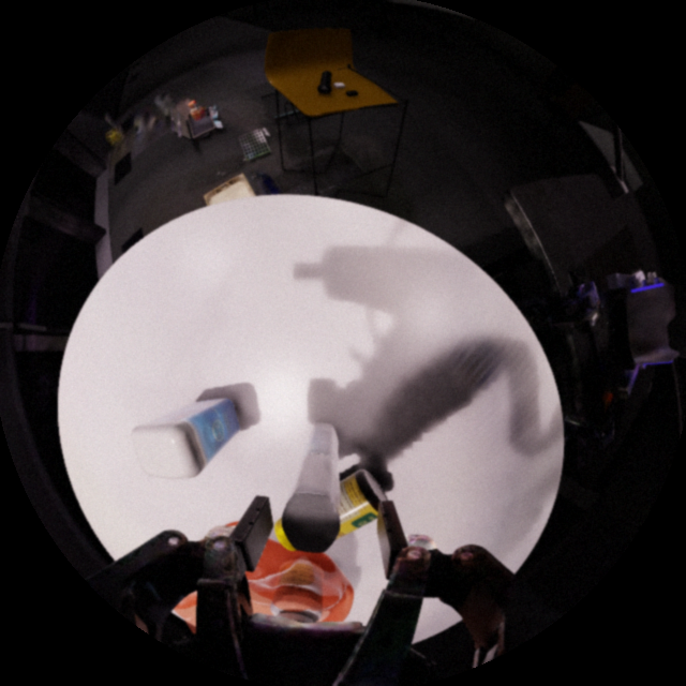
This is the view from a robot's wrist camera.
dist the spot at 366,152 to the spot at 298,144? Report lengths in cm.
47.9
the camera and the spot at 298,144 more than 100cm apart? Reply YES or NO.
YES
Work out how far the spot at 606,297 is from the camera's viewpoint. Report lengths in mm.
231
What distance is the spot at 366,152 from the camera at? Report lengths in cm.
128.8
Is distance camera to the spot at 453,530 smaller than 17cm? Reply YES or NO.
NO
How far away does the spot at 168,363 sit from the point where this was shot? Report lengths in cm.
21.5
